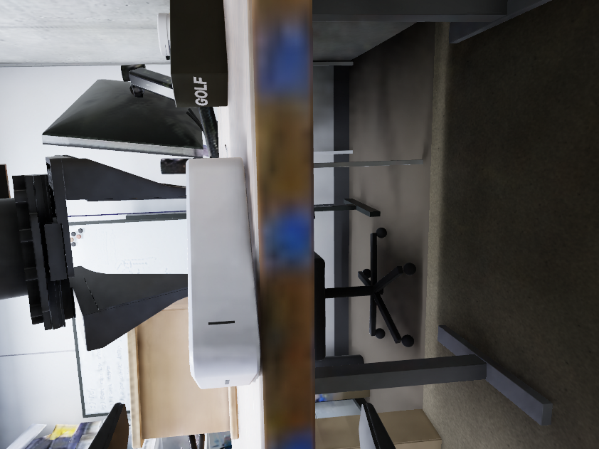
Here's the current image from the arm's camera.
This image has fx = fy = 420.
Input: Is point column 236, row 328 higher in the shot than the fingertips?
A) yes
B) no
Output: A)
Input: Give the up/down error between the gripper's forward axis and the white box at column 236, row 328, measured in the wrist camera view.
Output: 0.004m up
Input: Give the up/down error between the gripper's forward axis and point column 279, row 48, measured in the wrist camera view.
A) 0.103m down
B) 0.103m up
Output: B)
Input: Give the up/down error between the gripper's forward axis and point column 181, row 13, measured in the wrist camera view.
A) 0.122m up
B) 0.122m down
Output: A)
